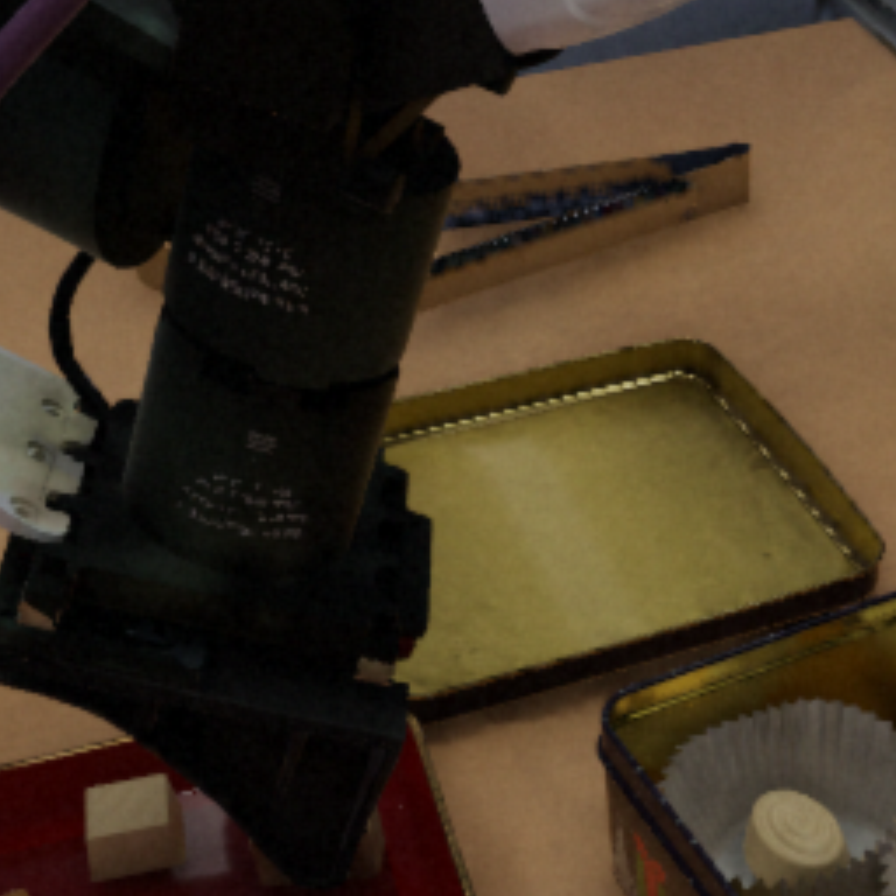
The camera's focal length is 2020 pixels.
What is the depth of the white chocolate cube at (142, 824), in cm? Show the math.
True span: about 2.8 cm
Endpoints: (88, 835), (181, 817)
Span in pixels = sqrt((181 - 88)^2 + (835 - 817)^2) = 95 px
Depth = focal length * true span / span in pixels = 2020 * 2.8 / 95 = 59.5 cm
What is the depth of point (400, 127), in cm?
42.0
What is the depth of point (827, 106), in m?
0.988
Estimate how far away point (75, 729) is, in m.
0.633
